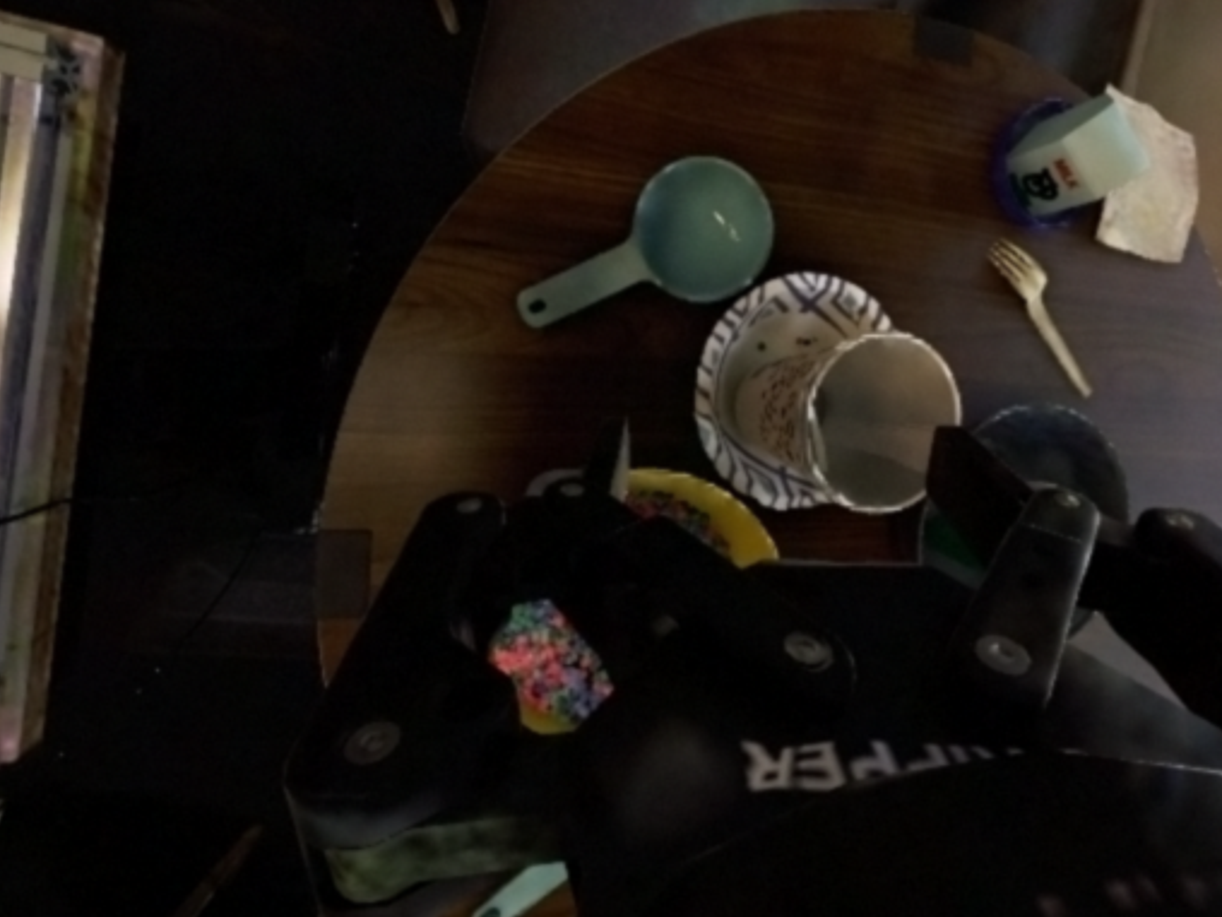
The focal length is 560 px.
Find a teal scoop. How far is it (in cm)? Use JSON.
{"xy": [718, 217], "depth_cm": 35.6}
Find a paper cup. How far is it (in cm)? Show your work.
Location: (912, 379)
Edge pixels: (838, 500), (916, 339)
Span in the image = √((916 - 838)² + (500 - 339)²) = 179 px
Physical span ≈ 8.8 cm
Distance = focal length × physical span / span in the image = 560 × 8.8 / 179 = 27.5 cm
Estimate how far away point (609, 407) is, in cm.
35.5
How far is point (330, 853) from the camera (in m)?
0.06
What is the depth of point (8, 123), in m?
0.42
